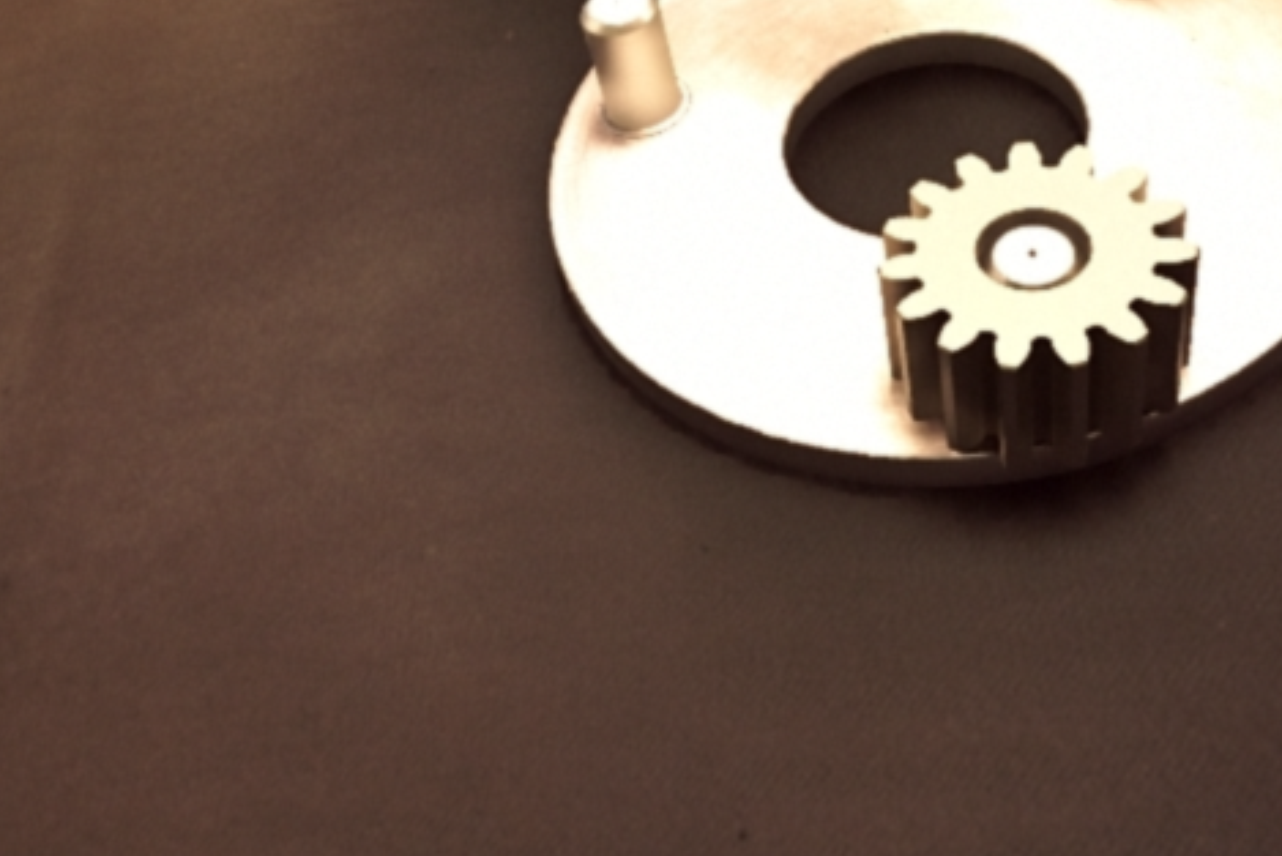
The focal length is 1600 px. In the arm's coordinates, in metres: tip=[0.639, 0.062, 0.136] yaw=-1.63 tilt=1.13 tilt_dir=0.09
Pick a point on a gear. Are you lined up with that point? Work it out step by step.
Gear: pixel (1094, 384)
Where the gripper would land if it went straight down: below the image
Offset right in the image ≈ 0.058 m
Offset up in the image ≈ 0.094 m
Image right, in the arm's axes = (cos(yaw), sin(yaw)) = (cos(-1.63), sin(-1.63)) = (-0.059, -0.998)
Image up, in the arm's axes = (-sin(yaw), cos(yaw)) = (0.998, -0.059)
Move = offset right × image right + offset up × image up = 0.058 × (-0.059, -0.998) + 0.094 × (0.998, -0.059) = (0.090, -0.063) m
Goal = tip + move = (0.639, 0.062) + (0.090, -0.063) = (0.729, -0.001) m
Distance to move = √(0.090² + (-0.063)²) = 0.110 m
Lined up (within 0.02 m)? 0.110 ≥ 0.02, so no
